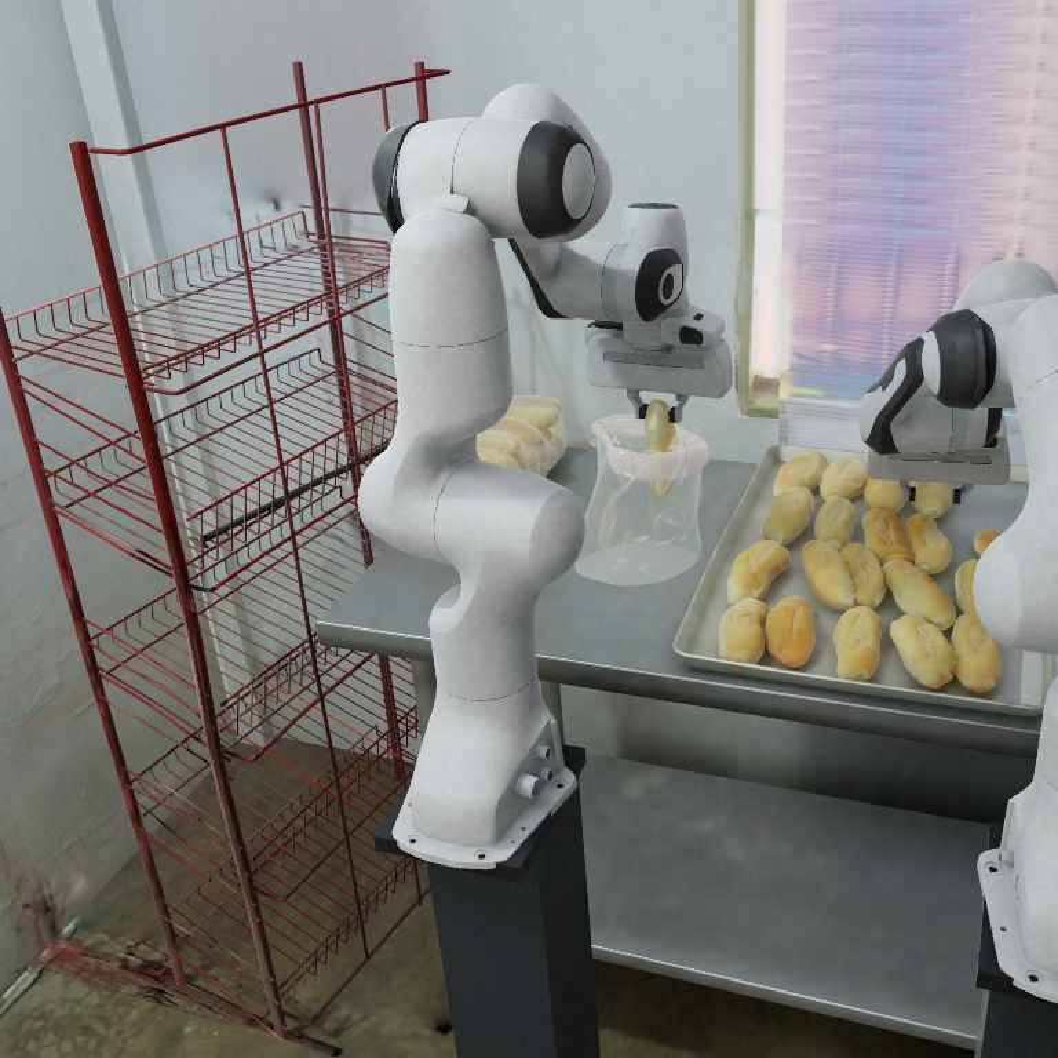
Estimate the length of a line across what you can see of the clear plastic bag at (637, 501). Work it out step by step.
True size: about 15.2 cm
Edges: (592, 496), (698, 509)
Size in the image = sqrt((698 - 592)^2 + (509 - 496)^2) = 107 px
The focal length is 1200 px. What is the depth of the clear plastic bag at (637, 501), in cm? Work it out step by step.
Depth = focal length * true size / size in the image = 1200 * 15.2 / 107 = 170.5 cm
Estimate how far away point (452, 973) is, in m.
1.464
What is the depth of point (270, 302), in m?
2.404
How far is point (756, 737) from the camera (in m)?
2.464
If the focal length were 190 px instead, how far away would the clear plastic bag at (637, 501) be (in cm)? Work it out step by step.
Depth = focal length * true size / size in the image = 190 * 15.2 / 107 = 27.0 cm
